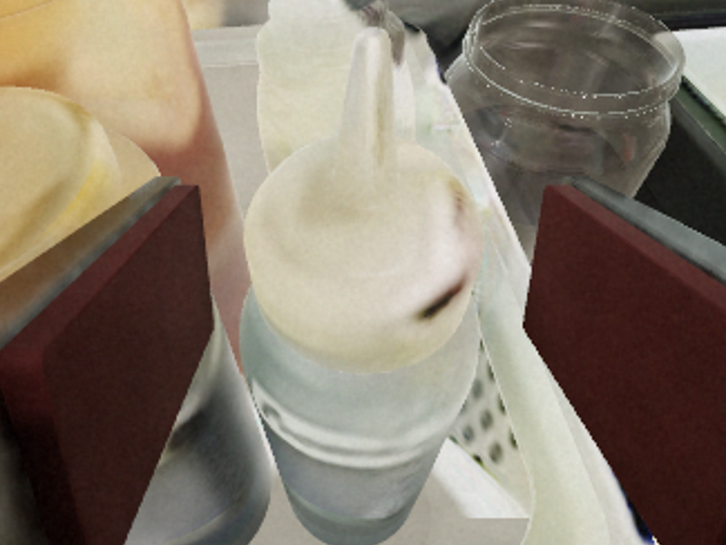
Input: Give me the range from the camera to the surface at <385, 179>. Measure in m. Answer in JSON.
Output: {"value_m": 0.073}
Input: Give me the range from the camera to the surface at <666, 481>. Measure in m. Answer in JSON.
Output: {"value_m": 0.047}
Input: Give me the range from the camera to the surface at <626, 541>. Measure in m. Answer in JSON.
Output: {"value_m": 0.120}
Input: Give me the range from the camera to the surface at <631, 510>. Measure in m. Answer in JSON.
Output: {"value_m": 0.121}
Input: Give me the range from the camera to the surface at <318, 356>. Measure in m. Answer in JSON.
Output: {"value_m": 0.084}
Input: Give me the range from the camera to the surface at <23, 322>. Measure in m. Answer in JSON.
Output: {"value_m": 0.035}
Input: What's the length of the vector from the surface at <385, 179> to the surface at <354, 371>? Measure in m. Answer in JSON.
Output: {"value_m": 0.033}
